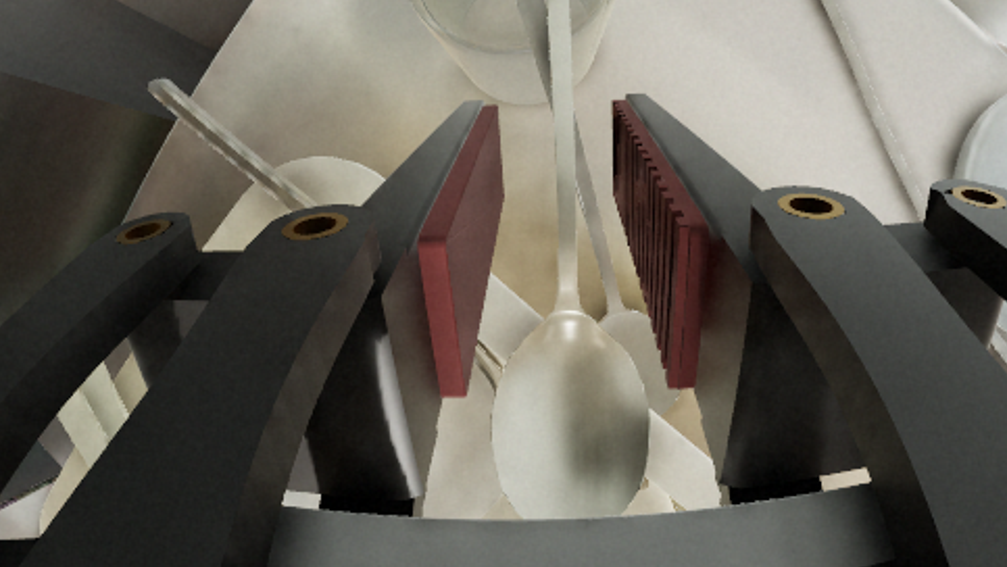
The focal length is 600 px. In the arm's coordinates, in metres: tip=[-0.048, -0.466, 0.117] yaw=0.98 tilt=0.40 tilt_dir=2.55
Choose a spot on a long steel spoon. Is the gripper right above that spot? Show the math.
Long steel spoon: pixel (586, 438)
Going straight down, the gripper lands at: (557, 172)
Offset right in the picture: about 0.007 m
Offset up in the picture: about -0.086 m
Picture right, in the arm's axes = (cos(yaw), sin(yaw)) = (cos(0.98), sin(0.98)) = (0.557, 0.830)
Picture up, in the arm's axes = (-sin(yaw), cos(yaw)) = (-0.830, 0.557)
Move = offset right * picture right + offset up * picture up = 0.007 * (0.557, 0.830) + (-0.086) * (-0.830, 0.557) = (0.075, -0.042) m
New position = tip + move = (-0.048, -0.466) + (0.075, -0.042) = (0.027, -0.508) m
Length of the move = sqrt(0.075^2 + (-0.042)^2) = 0.086 m
Lined up (within 0.02 m)? 0.086 >= 0.02, so no
